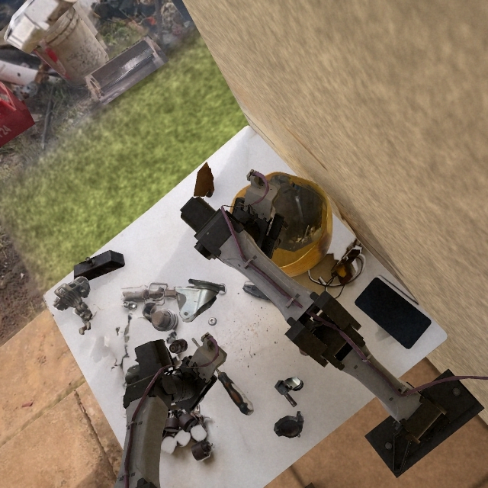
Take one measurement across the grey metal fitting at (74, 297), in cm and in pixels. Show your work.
Real size ≈ 11.5 cm
Endpoints: (61, 284), (92, 315)
Size in the image = √((92 - 61)² + (315 - 284)²) = 44 px
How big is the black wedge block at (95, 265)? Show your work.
Real size ≈ 13.9 cm
Endpoints: (74, 274), (123, 254)
Size in the image = √((123 - 74)² + (274 - 254)²) = 53 px
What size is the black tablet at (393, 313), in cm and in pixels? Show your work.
Real size ≈ 15.5 cm
Endpoints: (364, 289), (420, 336)
Size in the image = √((420 - 364)² + (336 - 289)²) = 73 px
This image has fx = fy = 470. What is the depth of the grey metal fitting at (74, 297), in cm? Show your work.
Distance = focal length · real size / size in the image = 470 · 11.5 / 44 = 122.8 cm
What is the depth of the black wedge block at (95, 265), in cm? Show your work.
Distance = focal length · real size / size in the image = 470 · 13.9 / 53 = 123.3 cm
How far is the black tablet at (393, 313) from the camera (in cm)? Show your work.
Distance = focal length · real size / size in the image = 470 · 15.5 / 73 = 99.8 cm
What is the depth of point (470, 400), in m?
0.95
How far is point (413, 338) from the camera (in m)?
1.03
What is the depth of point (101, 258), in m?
1.28
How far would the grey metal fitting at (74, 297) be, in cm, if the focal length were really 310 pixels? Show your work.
Distance = focal length · real size / size in the image = 310 · 11.5 / 44 = 81.0 cm
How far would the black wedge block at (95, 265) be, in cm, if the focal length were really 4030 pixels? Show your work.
Distance = focal length · real size / size in the image = 4030 · 13.9 / 53 = 1056.9 cm
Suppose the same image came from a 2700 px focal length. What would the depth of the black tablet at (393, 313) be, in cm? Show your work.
Distance = focal length · real size / size in the image = 2700 · 15.5 / 73 = 573.3 cm
